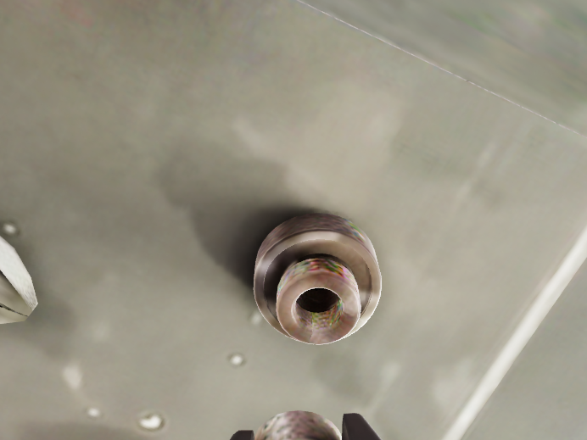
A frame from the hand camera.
The depth at the metal collar at [298, 436] is 4.2 in.
The spot at [492, 34] sits 5.6 in from the camera.
The distance from the camera to the spot at [392, 6] is 5.5 in.
The estimated depth of the dark metal bushing at [344, 321] from the camera is 5.7 in.
In this photo, of the spot at [263, 286] and the spot at [266, 434], the one closer to the camera is the spot at [266, 434].
